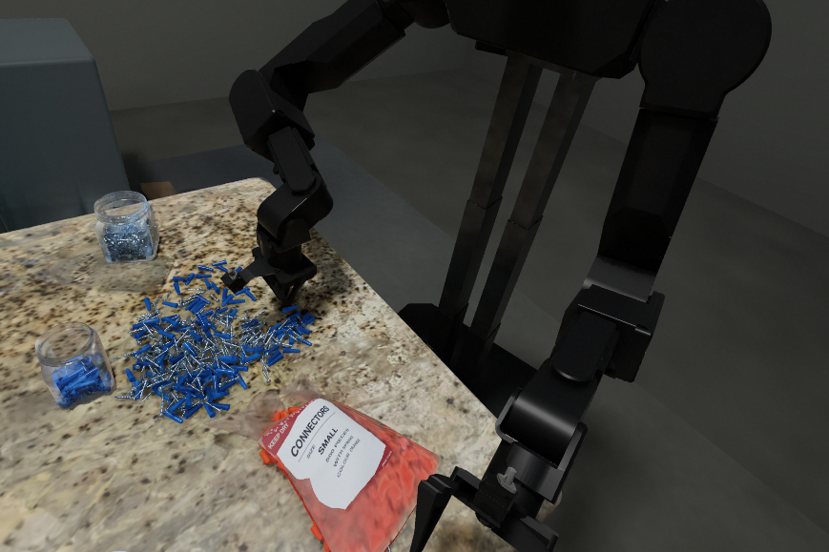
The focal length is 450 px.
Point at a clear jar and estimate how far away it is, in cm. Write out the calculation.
Position in the image: (64, 372)
Endpoints: (58, 324), (88, 401)
Span in pixels = √((88 − 58)² + (401 − 324)²) = 83 px
Physical span ≈ 11.6 cm
Distance from the camera = focal length × physical span / span in pixels = 450 × 11.6 / 83 = 62.9 cm
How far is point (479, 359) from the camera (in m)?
1.11
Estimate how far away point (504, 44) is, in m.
0.62
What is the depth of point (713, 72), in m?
0.48
